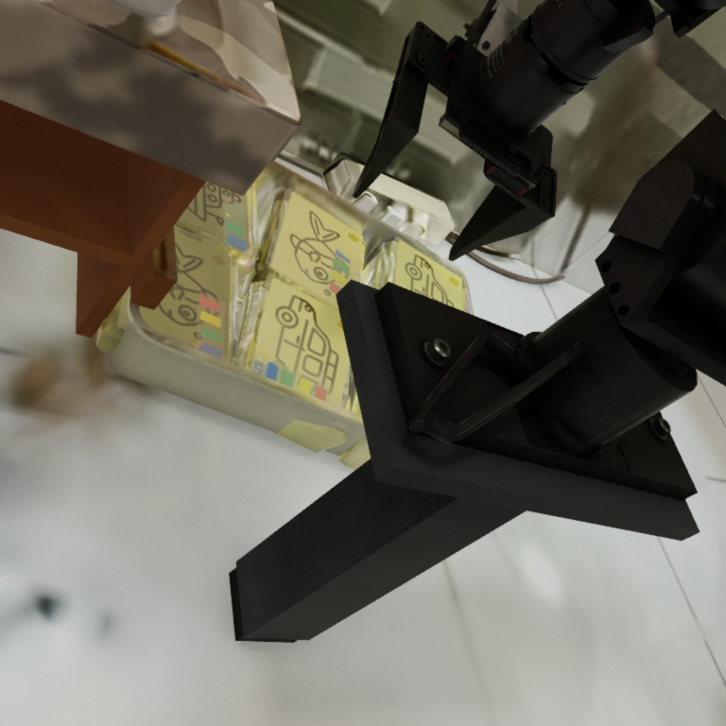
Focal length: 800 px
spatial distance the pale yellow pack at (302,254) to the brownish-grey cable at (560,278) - 60 cm
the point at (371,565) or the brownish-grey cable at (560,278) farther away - The brownish-grey cable at (560,278)
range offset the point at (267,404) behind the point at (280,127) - 19 cm
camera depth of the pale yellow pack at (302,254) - 73 cm
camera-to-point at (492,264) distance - 109 cm
